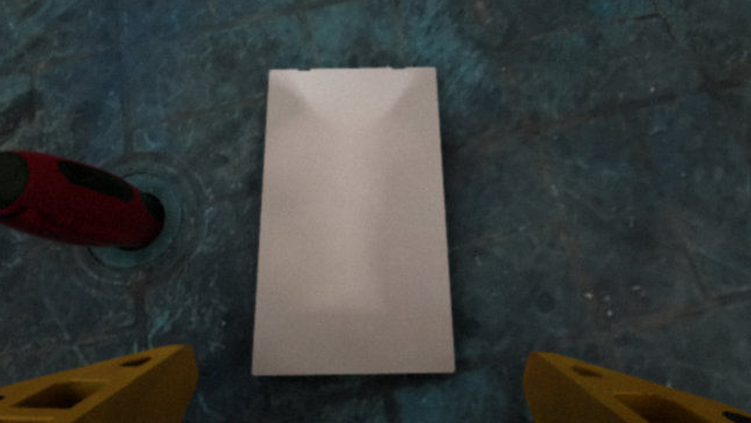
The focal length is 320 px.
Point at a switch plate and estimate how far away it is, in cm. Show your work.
Location: (344, 231)
Endpoints: (348, 68), (353, 374)
Span in the image = √((353 − 348)² + (374 − 68)²) = 306 px
Physical span ≈ 12.1 cm
Depth = focal length × physical span / span in the image = 320 × 12.1 / 306 = 12.7 cm
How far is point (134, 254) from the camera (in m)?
0.137
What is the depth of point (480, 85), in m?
0.151
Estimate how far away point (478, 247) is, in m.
0.134
